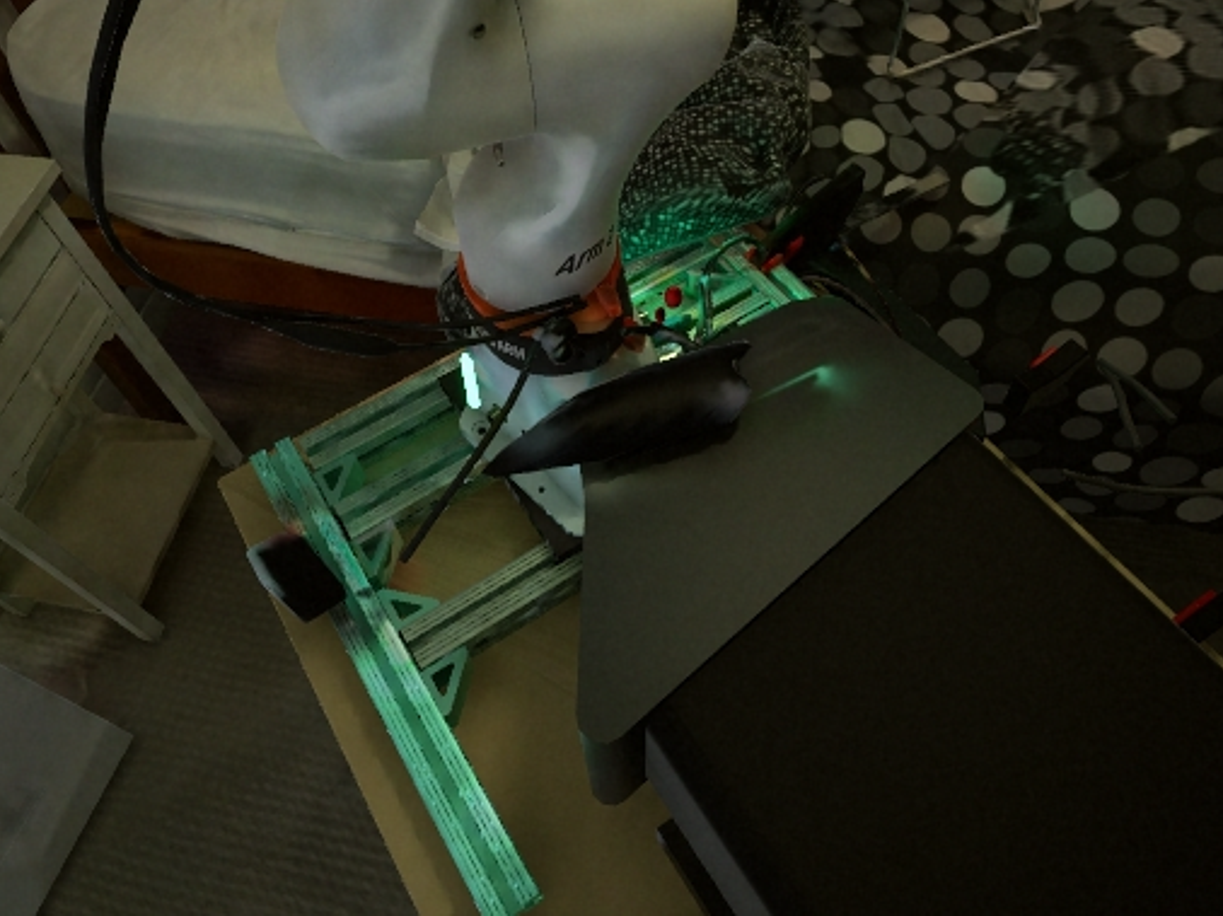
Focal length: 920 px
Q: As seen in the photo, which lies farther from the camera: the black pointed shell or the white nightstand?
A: white nightstand
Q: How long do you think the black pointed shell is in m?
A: 0.159
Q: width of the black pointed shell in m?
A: 0.049
